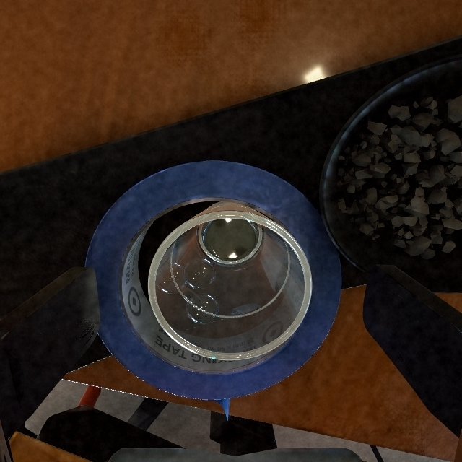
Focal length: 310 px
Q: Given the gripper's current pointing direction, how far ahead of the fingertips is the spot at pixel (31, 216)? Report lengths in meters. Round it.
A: Around 0.03 meters.
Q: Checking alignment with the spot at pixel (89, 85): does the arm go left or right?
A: Left.
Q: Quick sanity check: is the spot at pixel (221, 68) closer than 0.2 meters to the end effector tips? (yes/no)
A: Yes.
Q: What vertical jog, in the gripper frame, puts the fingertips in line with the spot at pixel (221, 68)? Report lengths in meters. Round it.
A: 0.08 meters up.
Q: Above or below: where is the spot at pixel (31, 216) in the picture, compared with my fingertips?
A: Above.
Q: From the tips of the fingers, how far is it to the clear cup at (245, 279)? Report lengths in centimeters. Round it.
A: Around 3 centimeters.
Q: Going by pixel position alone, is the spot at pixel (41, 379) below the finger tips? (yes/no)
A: Yes.
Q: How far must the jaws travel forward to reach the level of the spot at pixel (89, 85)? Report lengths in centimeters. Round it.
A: Around 5 centimeters.
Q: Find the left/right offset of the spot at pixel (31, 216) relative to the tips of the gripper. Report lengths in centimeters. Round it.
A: 9 centimeters left.
